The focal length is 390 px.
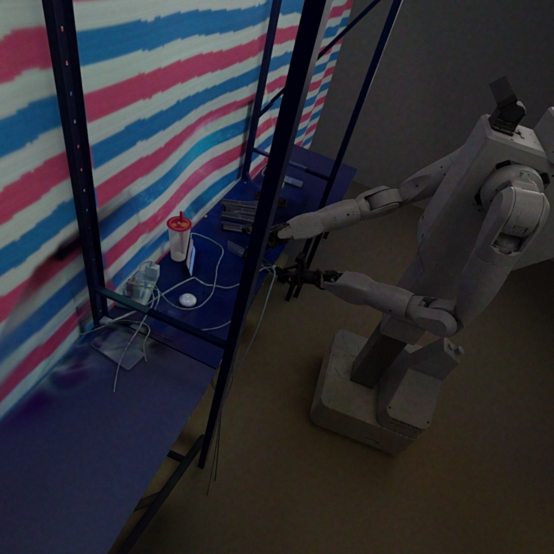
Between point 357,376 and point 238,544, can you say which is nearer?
point 238,544

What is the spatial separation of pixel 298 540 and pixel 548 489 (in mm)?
1402

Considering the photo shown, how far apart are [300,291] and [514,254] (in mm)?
1703

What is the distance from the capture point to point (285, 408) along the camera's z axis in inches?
81.20

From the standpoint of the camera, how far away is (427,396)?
5.887 ft

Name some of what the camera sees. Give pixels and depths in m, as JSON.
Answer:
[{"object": "cup", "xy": [179, 239], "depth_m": 1.491}]

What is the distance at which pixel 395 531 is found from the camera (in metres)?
1.766

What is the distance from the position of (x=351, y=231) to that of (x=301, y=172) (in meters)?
0.957

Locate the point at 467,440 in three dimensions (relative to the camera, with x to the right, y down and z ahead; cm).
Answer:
(105.1, 90.1, 217.4)

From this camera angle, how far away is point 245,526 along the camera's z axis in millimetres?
1650

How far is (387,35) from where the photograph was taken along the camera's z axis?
1508mm

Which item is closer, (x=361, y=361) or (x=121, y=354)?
(x=121, y=354)

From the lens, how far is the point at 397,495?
6.167 feet

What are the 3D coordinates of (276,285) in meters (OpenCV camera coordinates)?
(-0.002, 0.061, 2.677)

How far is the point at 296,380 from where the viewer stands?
2.198 metres

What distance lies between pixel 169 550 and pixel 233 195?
1.560m

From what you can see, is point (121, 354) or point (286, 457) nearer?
point (121, 354)

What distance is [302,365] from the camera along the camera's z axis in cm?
227.1
